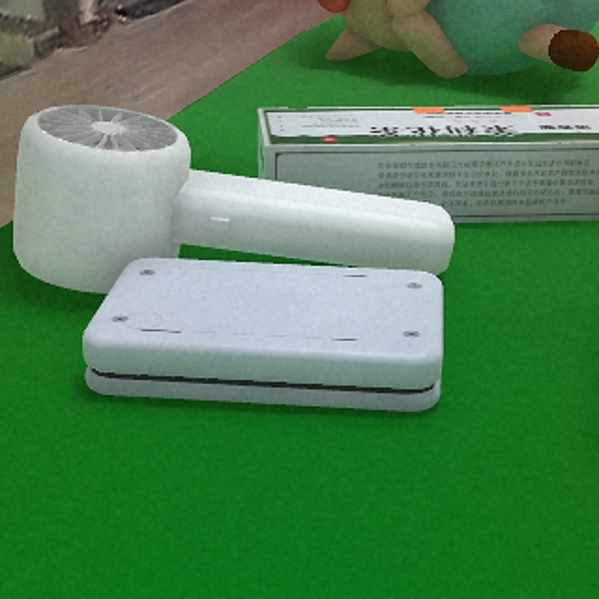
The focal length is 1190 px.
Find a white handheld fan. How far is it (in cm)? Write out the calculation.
Position in the image: (130, 173)
Edges: (15, 193), (452, 222)
Size in pixels = sqrt((452 - 15)^2 + (222 - 193)^2) = 438 px
True size ≈ 15.2 cm
Depth = focal length * true size / size in pixels = 1190 * 15.2 / 438 = 41.3 cm
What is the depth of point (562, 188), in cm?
49.5
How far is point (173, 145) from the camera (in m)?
0.407
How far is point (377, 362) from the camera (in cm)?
34.2
